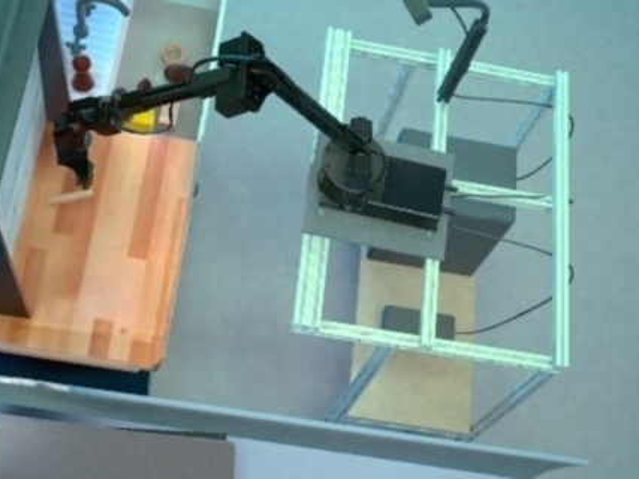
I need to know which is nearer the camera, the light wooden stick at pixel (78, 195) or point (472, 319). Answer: The light wooden stick at pixel (78, 195)
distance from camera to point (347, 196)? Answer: 1.58 m
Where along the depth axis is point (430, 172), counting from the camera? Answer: 1.63 m
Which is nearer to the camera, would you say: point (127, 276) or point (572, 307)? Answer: Point (127, 276)
